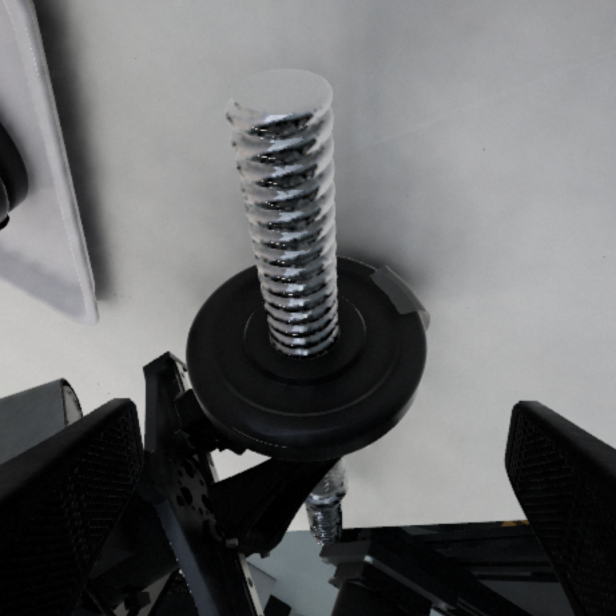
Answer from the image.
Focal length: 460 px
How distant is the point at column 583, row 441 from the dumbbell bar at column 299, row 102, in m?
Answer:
I'd say 0.096 m.
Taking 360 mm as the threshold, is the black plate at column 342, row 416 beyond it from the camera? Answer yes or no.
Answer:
No
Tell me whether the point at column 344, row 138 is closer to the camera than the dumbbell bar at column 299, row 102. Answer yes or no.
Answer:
No
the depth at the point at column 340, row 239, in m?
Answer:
0.206 m from the camera.
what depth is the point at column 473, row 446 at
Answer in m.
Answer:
About 0.284 m from the camera.
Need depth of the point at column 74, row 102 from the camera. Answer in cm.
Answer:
I'd say 21.3 cm.
